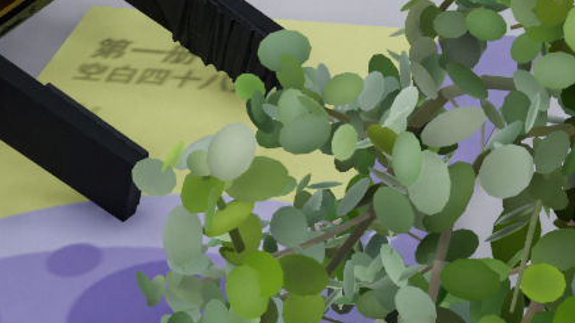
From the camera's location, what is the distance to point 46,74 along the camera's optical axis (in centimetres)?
121.3

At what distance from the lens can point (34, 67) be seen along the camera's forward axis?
4.030ft

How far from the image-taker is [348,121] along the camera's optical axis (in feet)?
2.972

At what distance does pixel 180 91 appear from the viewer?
119.0cm

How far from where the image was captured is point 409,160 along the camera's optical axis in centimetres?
79.1

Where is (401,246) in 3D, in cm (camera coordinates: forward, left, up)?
(109.0, -3.8, -2.8)

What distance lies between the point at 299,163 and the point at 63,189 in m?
0.083

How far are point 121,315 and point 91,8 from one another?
20.4 centimetres

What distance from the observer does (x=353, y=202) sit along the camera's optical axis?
938mm

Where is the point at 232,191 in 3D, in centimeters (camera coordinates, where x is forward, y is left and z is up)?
(72.3, 1.2, -0.7)

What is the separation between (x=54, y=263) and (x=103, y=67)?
125mm

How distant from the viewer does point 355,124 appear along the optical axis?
2.969 ft

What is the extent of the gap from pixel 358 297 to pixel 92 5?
44.5 cm

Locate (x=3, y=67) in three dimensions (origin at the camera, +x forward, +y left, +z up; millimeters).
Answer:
(1125, 97, 32)

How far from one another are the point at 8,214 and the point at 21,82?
4.8 centimetres

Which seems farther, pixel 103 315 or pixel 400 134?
pixel 103 315

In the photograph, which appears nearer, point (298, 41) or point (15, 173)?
point (298, 41)

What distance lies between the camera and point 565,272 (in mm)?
849

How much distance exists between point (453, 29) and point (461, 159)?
232 mm

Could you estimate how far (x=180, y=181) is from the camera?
114.0 centimetres

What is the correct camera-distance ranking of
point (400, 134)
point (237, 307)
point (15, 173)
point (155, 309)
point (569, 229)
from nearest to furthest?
point (237, 307)
point (400, 134)
point (569, 229)
point (155, 309)
point (15, 173)

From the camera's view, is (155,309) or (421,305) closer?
(421,305)

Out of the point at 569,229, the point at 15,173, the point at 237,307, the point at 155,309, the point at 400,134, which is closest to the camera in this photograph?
the point at 237,307
